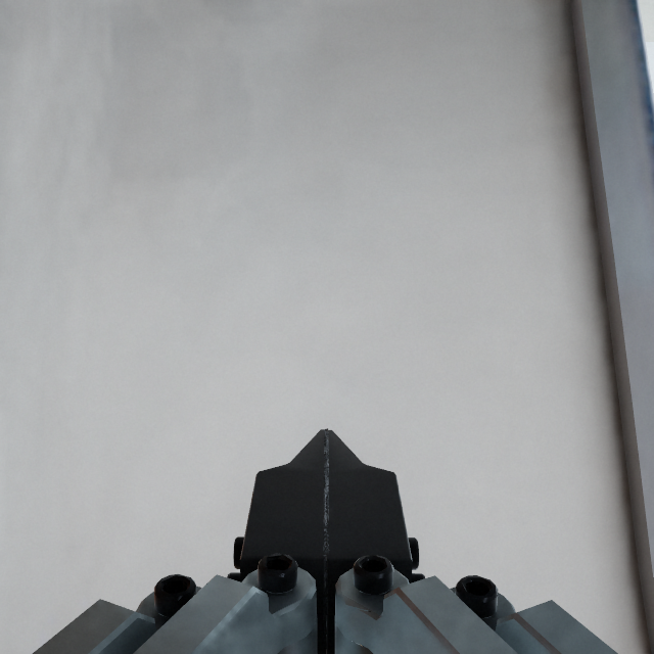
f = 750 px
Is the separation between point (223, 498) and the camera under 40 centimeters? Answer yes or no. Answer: Yes.
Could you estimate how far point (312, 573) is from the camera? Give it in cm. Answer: 10.7 centimeters.
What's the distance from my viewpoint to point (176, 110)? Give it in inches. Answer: 13.4 inches.
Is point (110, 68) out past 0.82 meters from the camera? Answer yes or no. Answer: No.
